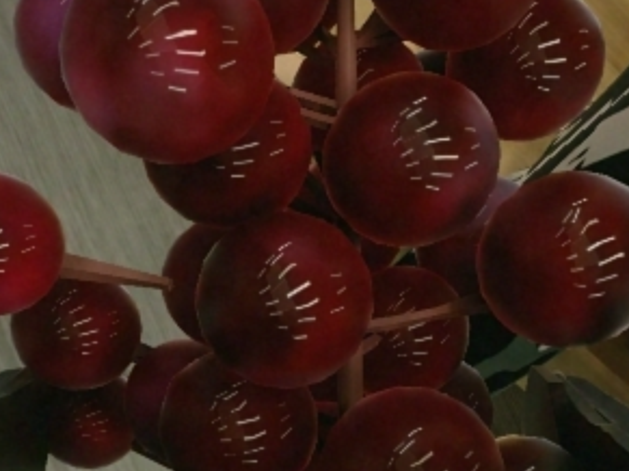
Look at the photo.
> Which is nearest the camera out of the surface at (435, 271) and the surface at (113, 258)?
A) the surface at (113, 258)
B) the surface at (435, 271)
B) the surface at (435, 271)
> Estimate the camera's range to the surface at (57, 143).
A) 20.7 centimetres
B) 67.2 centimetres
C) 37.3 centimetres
C) 37.3 centimetres
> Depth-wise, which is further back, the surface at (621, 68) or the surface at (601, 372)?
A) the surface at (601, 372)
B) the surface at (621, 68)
B) the surface at (621, 68)
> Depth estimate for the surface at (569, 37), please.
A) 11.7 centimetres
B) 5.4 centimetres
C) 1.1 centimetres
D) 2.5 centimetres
A) 11.7 centimetres
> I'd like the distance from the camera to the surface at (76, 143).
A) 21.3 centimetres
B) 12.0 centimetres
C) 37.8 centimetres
C) 37.8 centimetres
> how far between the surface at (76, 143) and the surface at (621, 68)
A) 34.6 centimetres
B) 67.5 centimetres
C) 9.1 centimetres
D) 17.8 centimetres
A) 34.6 centimetres
